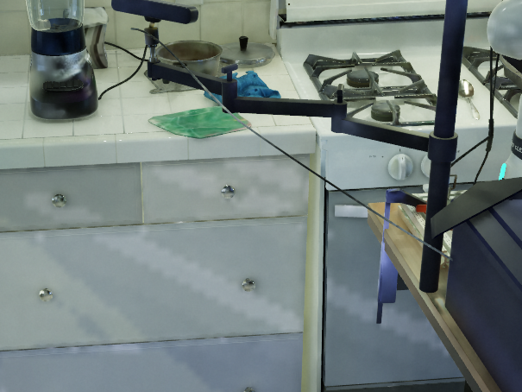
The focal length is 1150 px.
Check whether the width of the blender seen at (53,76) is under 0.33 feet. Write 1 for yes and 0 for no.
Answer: 0
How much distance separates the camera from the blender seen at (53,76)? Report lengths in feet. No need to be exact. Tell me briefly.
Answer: Somewhere near 8 feet.
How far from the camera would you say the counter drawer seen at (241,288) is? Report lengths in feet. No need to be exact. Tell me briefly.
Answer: About 9 feet.
